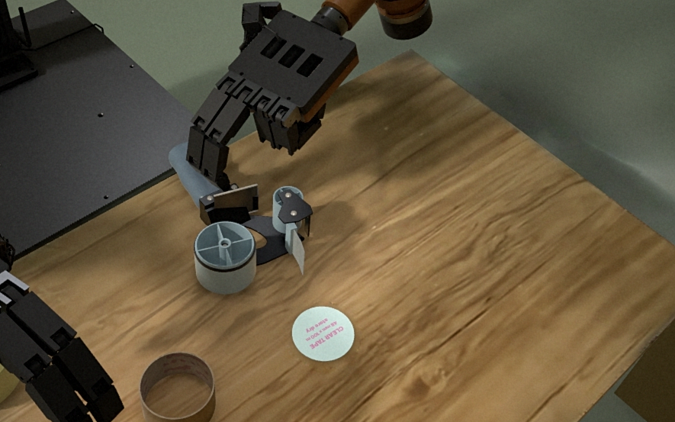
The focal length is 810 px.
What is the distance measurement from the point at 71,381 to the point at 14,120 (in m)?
1.108

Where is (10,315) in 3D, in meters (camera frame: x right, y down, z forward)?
(-0.276, 0.088, 0.687)

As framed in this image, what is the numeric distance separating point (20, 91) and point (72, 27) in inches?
9.13

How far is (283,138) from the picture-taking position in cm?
100.9

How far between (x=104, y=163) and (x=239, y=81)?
2.251 feet

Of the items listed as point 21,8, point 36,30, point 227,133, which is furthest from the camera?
point 36,30

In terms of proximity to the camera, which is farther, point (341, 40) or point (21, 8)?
point (21, 8)

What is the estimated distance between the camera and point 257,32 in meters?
1.067

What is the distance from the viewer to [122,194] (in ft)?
5.134

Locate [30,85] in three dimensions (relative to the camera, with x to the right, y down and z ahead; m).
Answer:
(-0.654, -0.266, 1.728)

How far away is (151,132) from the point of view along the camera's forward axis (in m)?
1.675

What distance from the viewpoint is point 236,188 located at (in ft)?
3.507

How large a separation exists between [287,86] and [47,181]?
75.8cm

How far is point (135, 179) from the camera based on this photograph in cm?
159.1

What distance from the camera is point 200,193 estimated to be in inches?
41.86

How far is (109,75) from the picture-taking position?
1.772m

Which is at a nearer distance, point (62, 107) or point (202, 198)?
point (202, 198)
